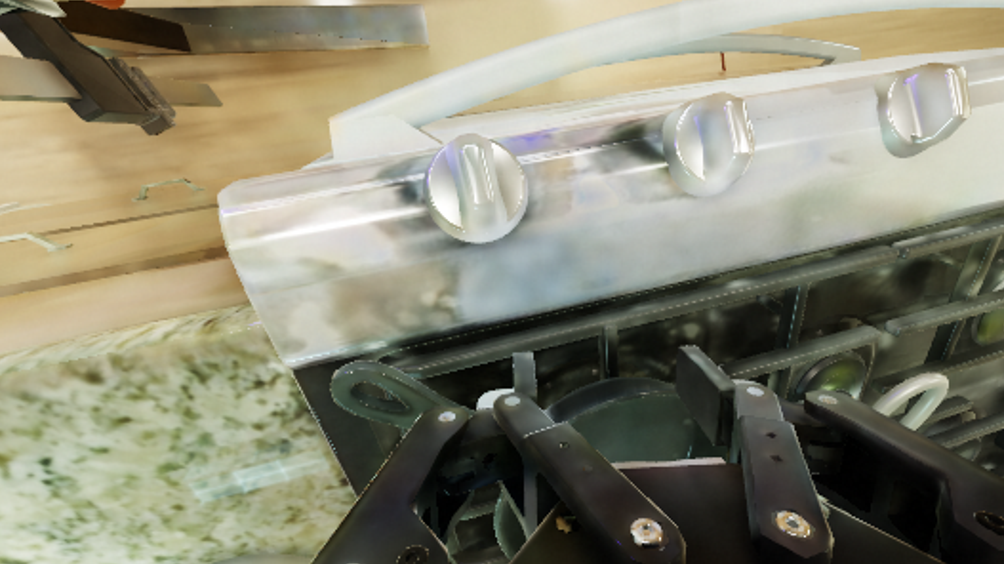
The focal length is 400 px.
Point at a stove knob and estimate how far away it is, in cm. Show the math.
Pixel: (461, 202)
Opposite edges: (438, 152), (514, 228)
Apparent size = sqrt((514 - 438)^2 + (228 - 152)^2) = 107 px
Actual size: about 4.8 cm
Depth = focal length * actual size / apparent size = 400 * 4.8 / 107 = 17.9 cm
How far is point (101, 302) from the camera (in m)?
0.29
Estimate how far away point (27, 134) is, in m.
0.82
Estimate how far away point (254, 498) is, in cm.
24.7
